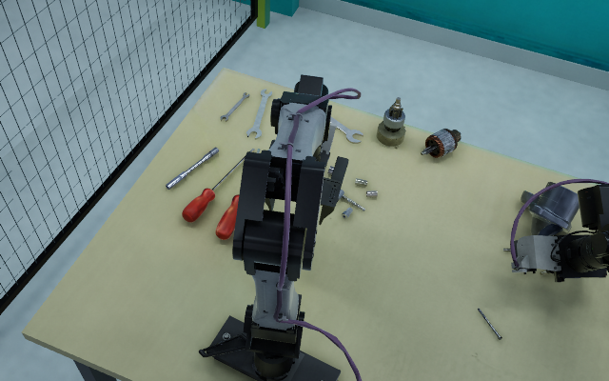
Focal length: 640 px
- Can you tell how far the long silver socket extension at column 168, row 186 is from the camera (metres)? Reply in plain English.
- Depth: 1.26 m.
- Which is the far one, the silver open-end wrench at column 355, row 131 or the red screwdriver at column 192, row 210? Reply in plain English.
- The silver open-end wrench, I'd say.
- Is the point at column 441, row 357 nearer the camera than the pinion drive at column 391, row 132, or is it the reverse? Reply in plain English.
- The point at column 441, row 357 is the nearer one.
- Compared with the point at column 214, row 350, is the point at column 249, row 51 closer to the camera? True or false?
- false
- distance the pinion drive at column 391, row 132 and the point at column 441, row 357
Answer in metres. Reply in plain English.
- Best guess: 0.50 m.
